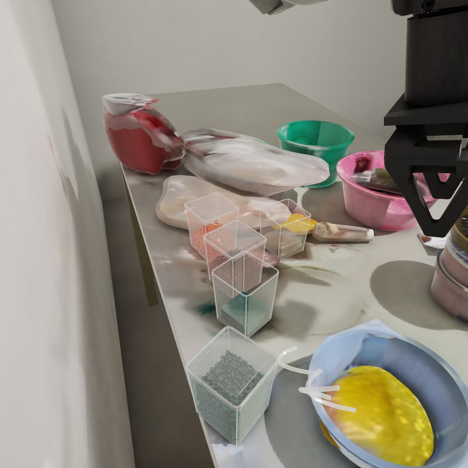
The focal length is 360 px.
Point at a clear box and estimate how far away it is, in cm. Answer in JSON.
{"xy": [247, 298], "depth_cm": 32.3}
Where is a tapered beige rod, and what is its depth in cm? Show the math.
Pixel: (338, 230)
Edges: (313, 231), (365, 231)
Apparent span = 365 - 313 = 52 px
Physical span: about 6.9 cm
Distance from the camera = focal length * physical span / apparent span = 360 * 6.9 / 52 = 47.8 cm
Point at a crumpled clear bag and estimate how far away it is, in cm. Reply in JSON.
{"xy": [241, 153], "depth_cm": 57.2}
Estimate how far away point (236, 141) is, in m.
0.610
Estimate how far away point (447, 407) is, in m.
0.278
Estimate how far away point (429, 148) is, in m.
0.237
